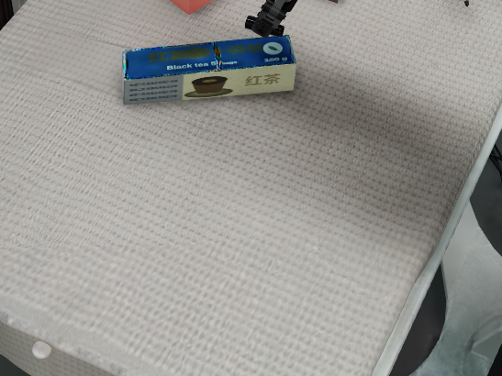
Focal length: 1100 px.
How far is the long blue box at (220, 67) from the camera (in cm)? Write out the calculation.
Physical size ~ 21.0 cm
Edges: (121, 77), (296, 61)
Apparent size = sqrt((296 - 121)**2 + (77 - 61)**2) = 176 px
Depth = focal length * physical size / apparent size = 1100 * 21.0 / 176 = 131.2 cm
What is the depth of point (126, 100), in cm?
132.7
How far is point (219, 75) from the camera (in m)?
1.31
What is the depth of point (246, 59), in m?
1.32
